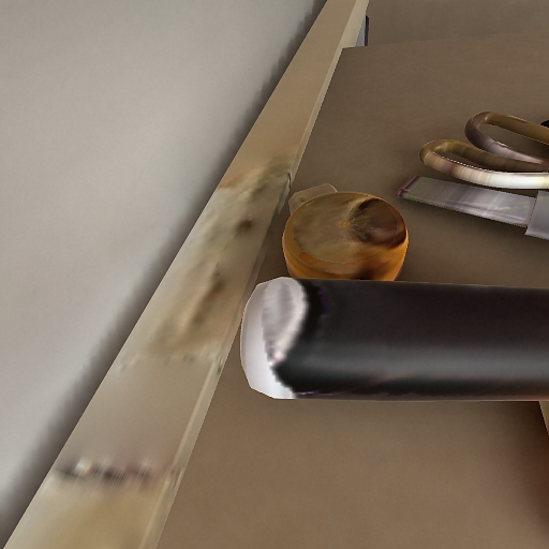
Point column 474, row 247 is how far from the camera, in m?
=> 0.195 metres
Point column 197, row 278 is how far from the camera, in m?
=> 0.199 metres
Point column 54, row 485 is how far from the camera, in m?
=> 0.137 metres
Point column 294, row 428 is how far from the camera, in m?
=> 0.146 metres
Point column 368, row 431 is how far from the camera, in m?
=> 0.141 metres
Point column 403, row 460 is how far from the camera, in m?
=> 0.132 metres
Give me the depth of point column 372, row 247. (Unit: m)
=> 0.162 metres
